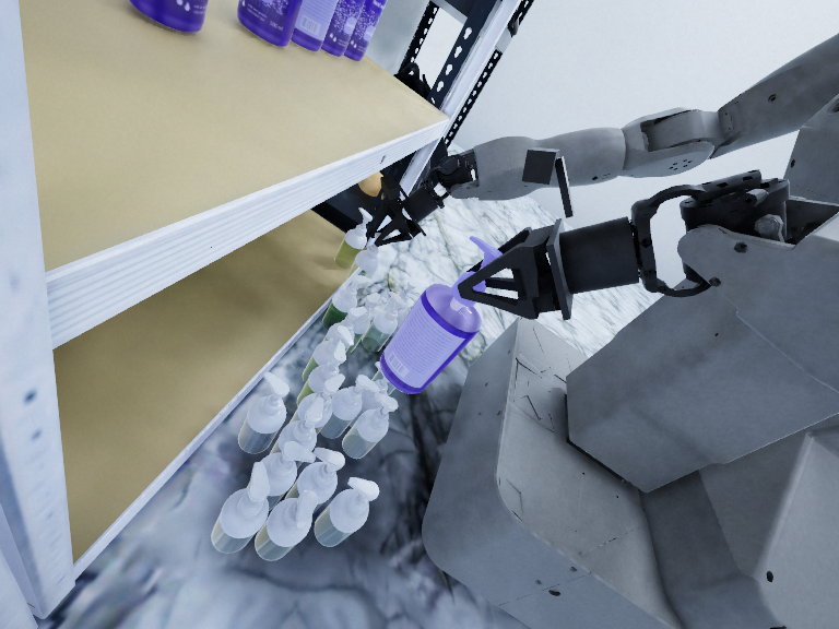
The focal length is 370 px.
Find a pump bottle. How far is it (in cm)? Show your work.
Location: (330, 524)
Edge pixels: (327, 506), (353, 532)
Span in pixels = √((353 − 327)² + (532 − 506)²) = 37 px
Physical span ≈ 5.1 cm
Depth = focal length × physical span / span in pixels = 370 × 5.1 / 37 = 51.0 cm
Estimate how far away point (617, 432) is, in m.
0.537
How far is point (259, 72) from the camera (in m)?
0.415
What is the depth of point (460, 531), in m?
0.502
